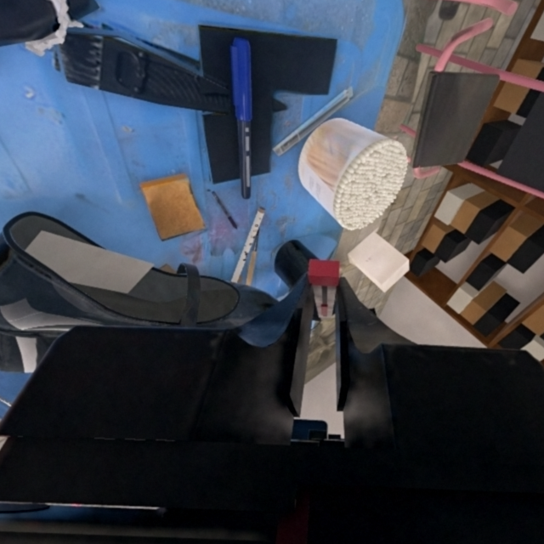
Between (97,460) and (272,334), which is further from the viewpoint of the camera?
(272,334)

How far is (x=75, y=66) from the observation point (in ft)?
0.576

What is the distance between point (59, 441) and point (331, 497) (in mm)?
27

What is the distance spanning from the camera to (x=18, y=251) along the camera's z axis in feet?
0.604

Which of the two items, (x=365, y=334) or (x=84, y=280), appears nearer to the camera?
(x=365, y=334)

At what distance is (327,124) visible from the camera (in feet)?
0.867

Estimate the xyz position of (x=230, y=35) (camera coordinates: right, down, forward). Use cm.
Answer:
(-2.2, -16.4, 19.3)

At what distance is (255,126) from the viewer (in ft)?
0.794

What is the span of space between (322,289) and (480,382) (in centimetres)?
11.0

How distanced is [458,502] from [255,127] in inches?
10.56

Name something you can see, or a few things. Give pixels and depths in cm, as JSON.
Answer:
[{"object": "black brush", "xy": [155, 71], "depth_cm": 18.8}, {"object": "orange block", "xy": [164, 209], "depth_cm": 25.3}, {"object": "clear blade case", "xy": [342, 97], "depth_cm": 25.4}]

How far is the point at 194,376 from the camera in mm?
33

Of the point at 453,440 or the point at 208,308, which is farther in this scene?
the point at 208,308

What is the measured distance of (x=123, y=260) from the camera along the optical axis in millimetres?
259

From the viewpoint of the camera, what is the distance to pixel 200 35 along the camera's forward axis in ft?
0.614

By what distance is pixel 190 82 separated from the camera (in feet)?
0.651

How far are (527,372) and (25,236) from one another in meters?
0.276

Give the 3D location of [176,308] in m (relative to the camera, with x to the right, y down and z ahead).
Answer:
(-0.089, 0.038, 0.317)
